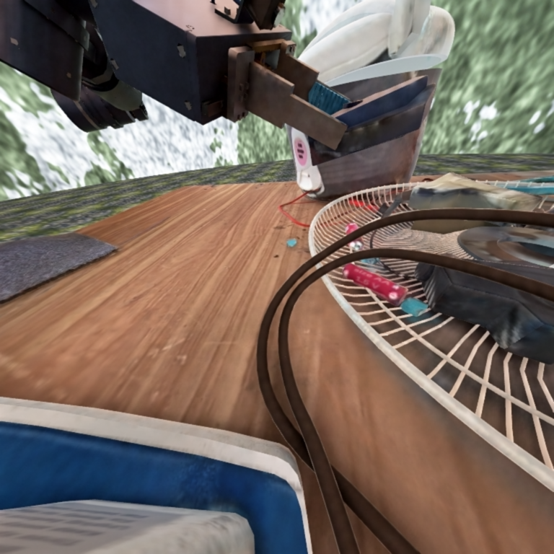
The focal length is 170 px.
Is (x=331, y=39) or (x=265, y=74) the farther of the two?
(x=331, y=39)

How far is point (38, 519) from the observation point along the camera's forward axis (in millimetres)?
30

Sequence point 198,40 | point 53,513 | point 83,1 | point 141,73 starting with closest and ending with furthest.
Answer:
1. point 53,513
2. point 198,40
3. point 141,73
4. point 83,1

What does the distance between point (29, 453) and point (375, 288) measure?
0.545 feet

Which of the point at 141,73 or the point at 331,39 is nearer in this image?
the point at 141,73

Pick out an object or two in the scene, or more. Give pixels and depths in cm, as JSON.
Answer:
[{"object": "grey cloth", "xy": [55, 253], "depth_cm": 22.8}, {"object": "red battery", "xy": [389, 289], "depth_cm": 11.8}, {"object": "white wire fan guard", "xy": [534, 464], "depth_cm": 4.2}]

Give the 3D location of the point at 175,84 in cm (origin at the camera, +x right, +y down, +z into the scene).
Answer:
(-6.9, -13.2, 12.0)

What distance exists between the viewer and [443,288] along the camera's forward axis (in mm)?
107

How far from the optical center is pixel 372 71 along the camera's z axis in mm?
330

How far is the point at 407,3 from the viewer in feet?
0.53

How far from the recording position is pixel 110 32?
0.11 m

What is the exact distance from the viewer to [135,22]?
0.339ft

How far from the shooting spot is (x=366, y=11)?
18.7 cm

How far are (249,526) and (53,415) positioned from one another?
73mm

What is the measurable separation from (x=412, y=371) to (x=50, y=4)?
38.0 centimetres

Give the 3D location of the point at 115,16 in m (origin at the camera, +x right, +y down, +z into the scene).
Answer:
(-0.097, -0.156, 0.105)

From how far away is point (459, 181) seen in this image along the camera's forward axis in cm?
16.9
